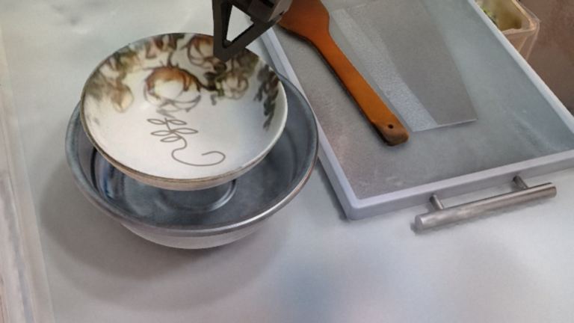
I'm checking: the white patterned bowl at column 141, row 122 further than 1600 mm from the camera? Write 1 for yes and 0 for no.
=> 0
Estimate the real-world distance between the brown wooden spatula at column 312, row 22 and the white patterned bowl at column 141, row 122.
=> 266 mm
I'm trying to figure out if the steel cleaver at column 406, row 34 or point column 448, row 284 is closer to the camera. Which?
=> Point column 448, row 284
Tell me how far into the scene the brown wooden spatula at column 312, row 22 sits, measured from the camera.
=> 833 mm
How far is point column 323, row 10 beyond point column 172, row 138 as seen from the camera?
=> 192 mm
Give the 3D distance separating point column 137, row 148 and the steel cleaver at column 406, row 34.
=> 362 mm
